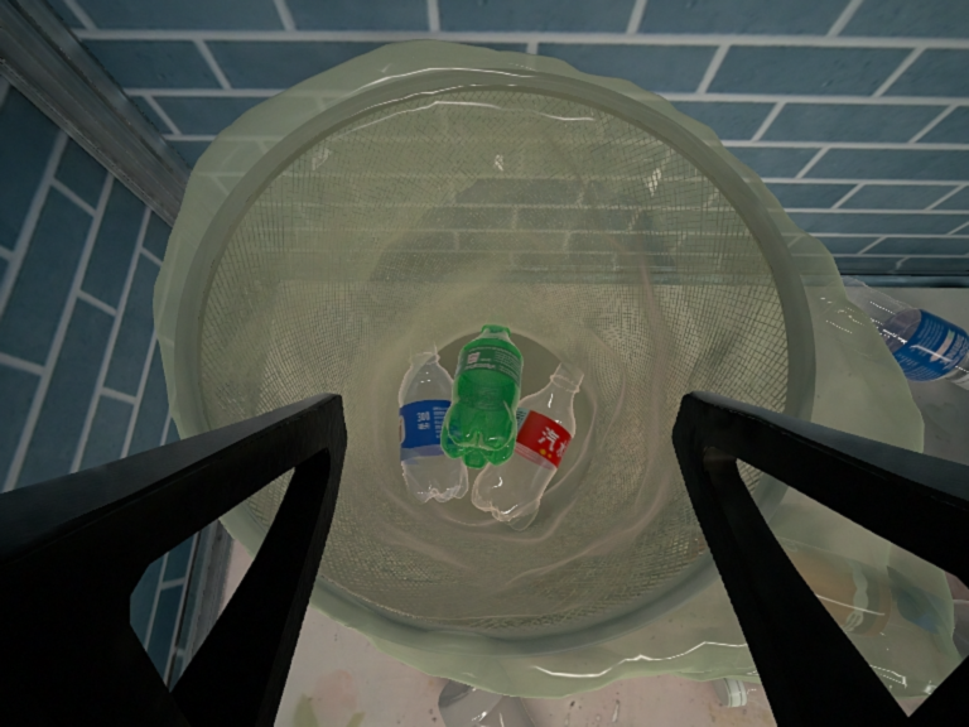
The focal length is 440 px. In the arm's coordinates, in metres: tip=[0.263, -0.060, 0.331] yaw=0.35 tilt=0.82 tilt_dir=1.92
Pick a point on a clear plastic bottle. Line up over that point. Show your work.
Clear plastic bottle: pixel (506, 499)
Going straight down, the gripper lands at: (493, 484)
Offset right in the image ~ 0.011 m
Offset up in the image ~ -0.011 m
Image right, in the arm's axes = (cos(yaw), sin(yaw)) = (cos(0.35), sin(0.35)) = (0.939, 0.343)
Image up, in the arm's axes = (-sin(yaw), cos(yaw)) = (-0.343, 0.939)
Move = offset right * image right + offset up * image up = 0.011 * (0.939, 0.343) + (-0.011) * (-0.343, 0.939) = (0.014, -0.007) m
Goal = tip + move = (0.263, -0.060) + (0.014, -0.007) = (0.277, -0.067) m
Distance to move = sqrt(0.014**2 + (-0.007)**2) = 0.016 m
Already lined up (within 0.02 m)? 0.016 < 0.02, so yes
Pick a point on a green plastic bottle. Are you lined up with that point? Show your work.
Green plastic bottle: pixel (477, 424)
Going straight down, the gripper lands at: (493, 484)
Offset right in the image ~ -0.013 m
Offset up in the image ~ 0.044 m
Image right, in the arm's axes = (cos(yaw), sin(yaw)) = (cos(0.35), sin(0.35)) = (0.939, 0.343)
Image up, in the arm's axes = (-sin(yaw), cos(yaw)) = (-0.343, 0.939)
Move = offset right * image right + offset up * image up = -0.013 * (0.939, 0.343) + 0.044 * (-0.343, 0.939) = (-0.027, 0.037) m
Goal = tip + move = (0.263, -0.060) + (-0.027, 0.037) = (0.236, -0.023) m
Distance to move = sqrt((-0.027)**2 + 0.037**2) = 0.046 m
Lined up (within 0.02 m)? 0.046 >= 0.02, so no
